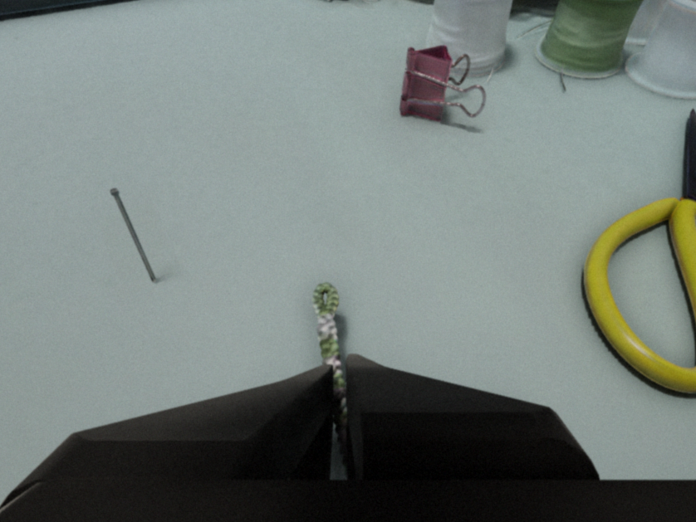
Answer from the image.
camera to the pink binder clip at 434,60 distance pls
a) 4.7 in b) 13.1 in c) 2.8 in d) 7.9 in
d
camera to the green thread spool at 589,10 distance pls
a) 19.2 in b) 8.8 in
b
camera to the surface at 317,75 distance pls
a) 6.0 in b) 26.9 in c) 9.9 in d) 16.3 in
c
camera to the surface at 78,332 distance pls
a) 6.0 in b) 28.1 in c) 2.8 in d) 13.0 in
a
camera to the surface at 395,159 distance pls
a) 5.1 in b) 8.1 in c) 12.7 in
b
